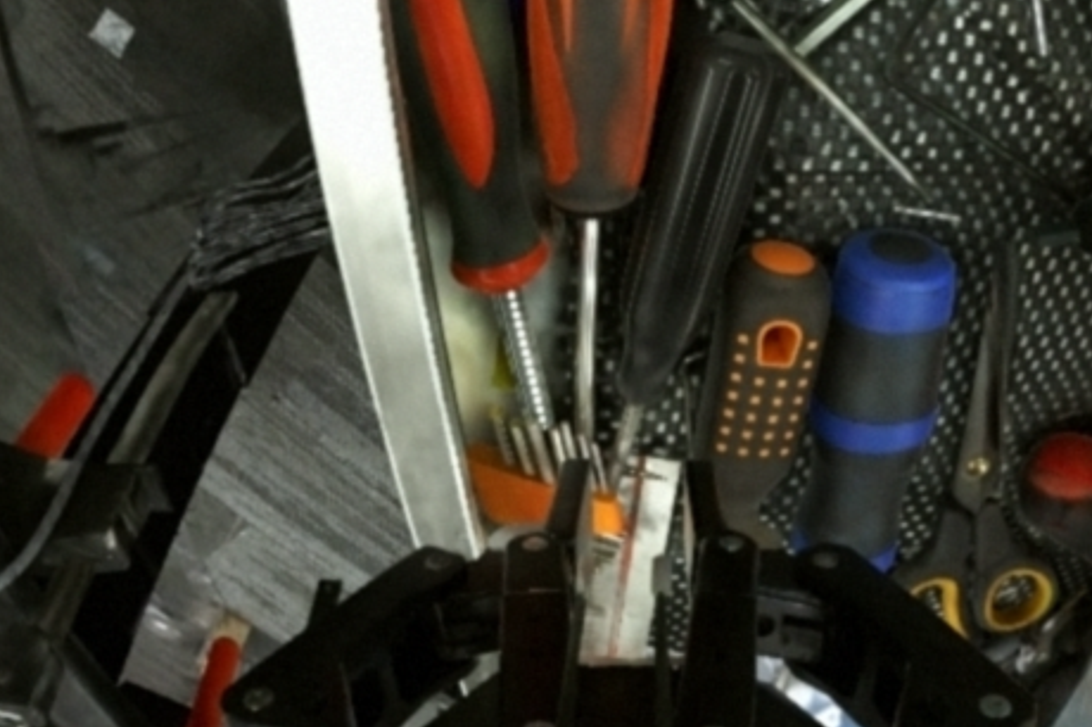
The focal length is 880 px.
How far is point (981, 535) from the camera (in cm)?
30.4
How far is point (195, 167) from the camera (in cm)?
95.7
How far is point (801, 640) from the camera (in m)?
0.168
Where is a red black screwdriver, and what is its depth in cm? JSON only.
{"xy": [485, 205], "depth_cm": 20.4}
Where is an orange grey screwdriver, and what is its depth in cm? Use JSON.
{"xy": [594, 46], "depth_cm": 17.0}
